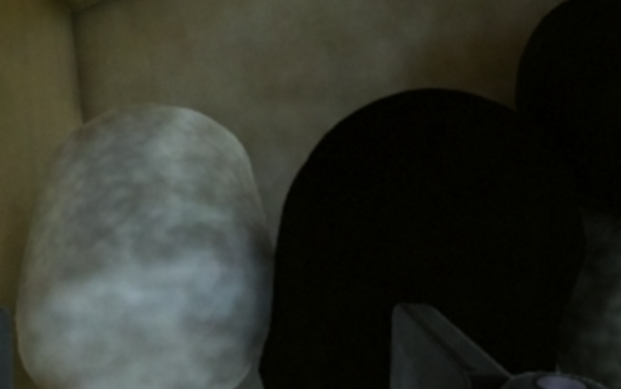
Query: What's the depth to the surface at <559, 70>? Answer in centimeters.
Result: Depth: 18.8 cm.
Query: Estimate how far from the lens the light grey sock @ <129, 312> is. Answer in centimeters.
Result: Looks like 16.3 cm.
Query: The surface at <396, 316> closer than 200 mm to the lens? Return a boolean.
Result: true
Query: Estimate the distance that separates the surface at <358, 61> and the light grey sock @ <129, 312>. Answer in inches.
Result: Close to 5.2 in.
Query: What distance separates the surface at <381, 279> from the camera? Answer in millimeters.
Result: 151 mm from the camera.
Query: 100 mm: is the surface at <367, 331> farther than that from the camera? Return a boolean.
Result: true
